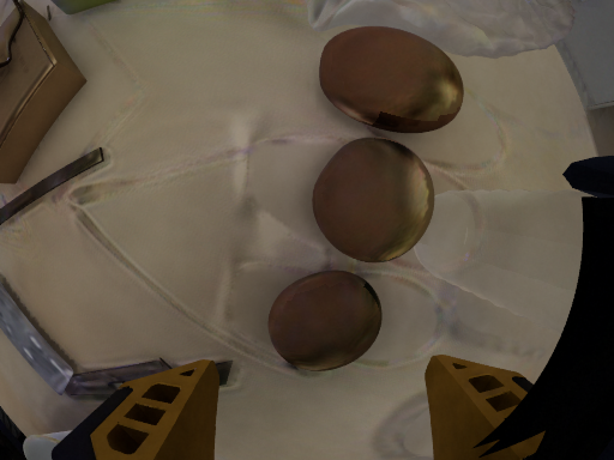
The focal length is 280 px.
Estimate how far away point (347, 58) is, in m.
0.110
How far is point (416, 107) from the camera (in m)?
0.117
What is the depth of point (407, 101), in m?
0.115
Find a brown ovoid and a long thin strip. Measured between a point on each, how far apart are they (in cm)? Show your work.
Brown ovoid: pixel (332, 321), depth ≈ 12.0 cm
Long thin strip: pixel (50, 186), depth ≈ 12.6 cm
Difference in the image plane ≈ 19.2 cm
Depth difference = 12.6 − 12.0 = 0.6 cm
Distance = √(difference in the image plane² + depth difference²) = √(19.2² + 0.6²) = 19.2 cm
